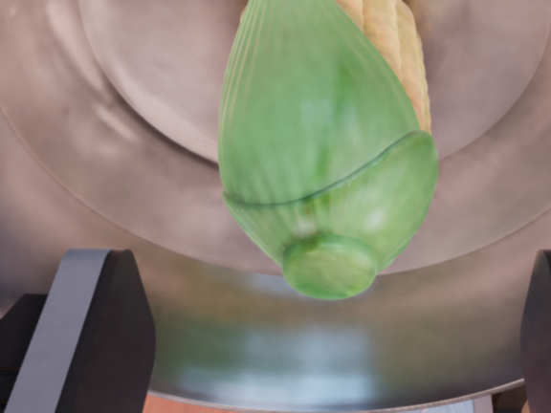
Query: How far should the end effector advance along its axis to be level with the spot at (68, 87)? Answer in inches. Number only.
Result: 2.3
Query: How far forward, along the gripper's axis, is the spot at (469, 265) from the tips of the jaws? Answer in inches. Number only.
Result: 1.8
Query: What's the left-right separation from the fingertips to the spot at (68, 87)? Answer in inches. Number only. Count right as positive.
Result: -2.0
Query: Robot self-check: advance 1.3in in gripper direction; still short of the spot at (170, 36)?
Result: Yes.
Query: Would the tool's pointing direction hit within 0.8in of the spot at (170, 36)?
Result: No.
Query: Is the spot at (469, 265) right of the gripper or left of it?
Result: right
